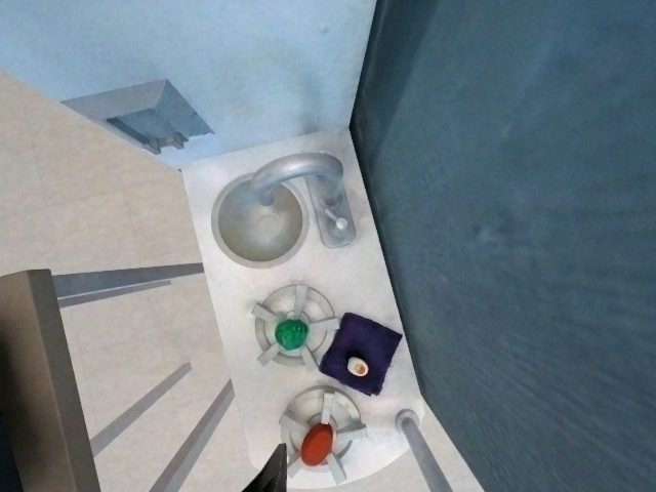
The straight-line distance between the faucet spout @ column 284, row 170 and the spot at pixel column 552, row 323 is 7.7 inches.
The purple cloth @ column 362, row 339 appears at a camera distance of 12.4 inches.
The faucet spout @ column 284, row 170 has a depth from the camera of 6.3 inches.
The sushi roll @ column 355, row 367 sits 11.1 inches from the camera.
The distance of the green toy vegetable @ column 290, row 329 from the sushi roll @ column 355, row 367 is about 4.5 inches.
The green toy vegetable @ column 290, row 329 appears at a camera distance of 10.5 inches.
